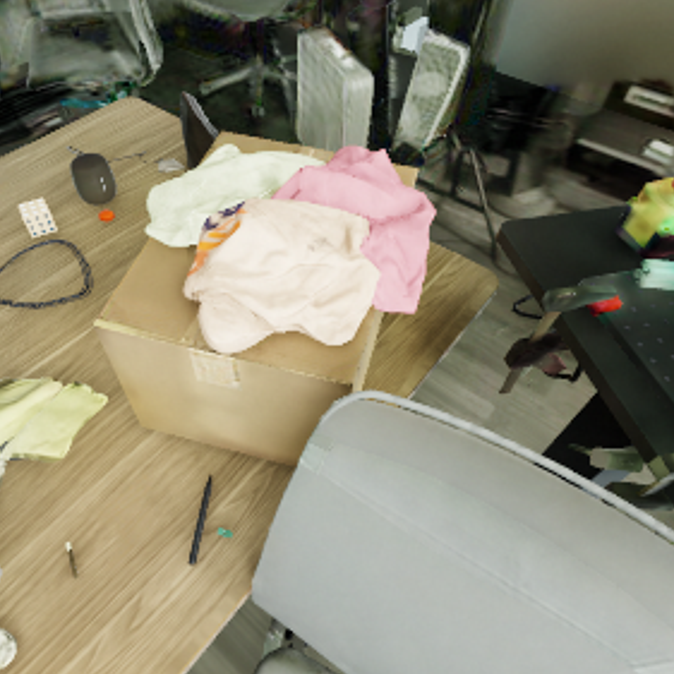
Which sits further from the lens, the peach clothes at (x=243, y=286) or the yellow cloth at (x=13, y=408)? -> the yellow cloth
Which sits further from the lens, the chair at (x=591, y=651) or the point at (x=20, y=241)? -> the point at (x=20, y=241)
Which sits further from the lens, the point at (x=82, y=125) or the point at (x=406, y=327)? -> the point at (x=82, y=125)
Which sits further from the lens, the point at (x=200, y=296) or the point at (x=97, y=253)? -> the point at (x=97, y=253)
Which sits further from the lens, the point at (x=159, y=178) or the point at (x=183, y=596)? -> the point at (x=159, y=178)
